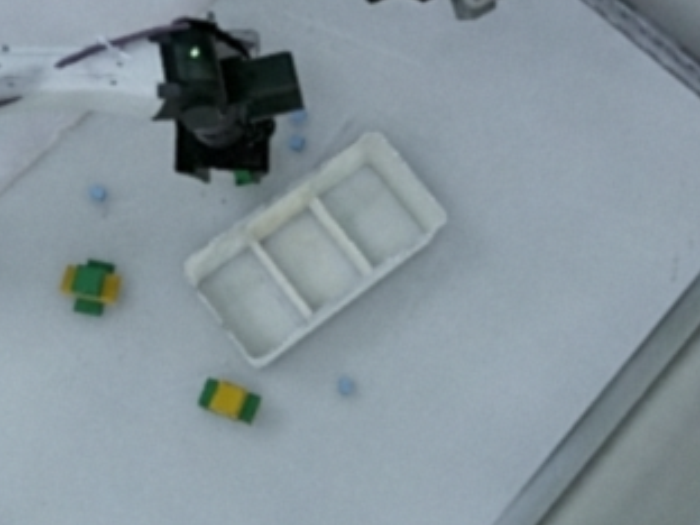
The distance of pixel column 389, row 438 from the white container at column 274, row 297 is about 0.7 feet.
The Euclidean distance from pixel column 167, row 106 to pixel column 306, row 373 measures 1.4 feet.
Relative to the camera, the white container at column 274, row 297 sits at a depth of 4.1 feet.
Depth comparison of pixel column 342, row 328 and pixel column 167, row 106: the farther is pixel column 342, row 328.
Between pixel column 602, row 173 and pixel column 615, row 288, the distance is 0.5 feet.
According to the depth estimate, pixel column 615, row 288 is 4.2 feet from the camera.
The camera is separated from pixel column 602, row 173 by 4.3 feet.
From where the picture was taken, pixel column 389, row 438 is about 4.0 feet away.
